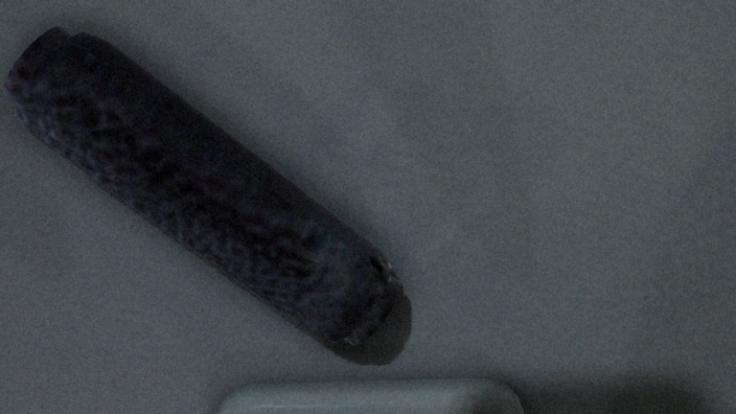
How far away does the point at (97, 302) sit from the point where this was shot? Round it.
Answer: 11 centimetres
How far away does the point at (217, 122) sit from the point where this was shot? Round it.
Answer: 10 centimetres
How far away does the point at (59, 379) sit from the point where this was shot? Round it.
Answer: 11 centimetres
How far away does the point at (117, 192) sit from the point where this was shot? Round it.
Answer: 9 centimetres
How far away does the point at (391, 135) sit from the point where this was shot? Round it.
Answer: 10 centimetres
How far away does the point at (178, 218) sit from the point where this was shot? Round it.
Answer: 9 centimetres
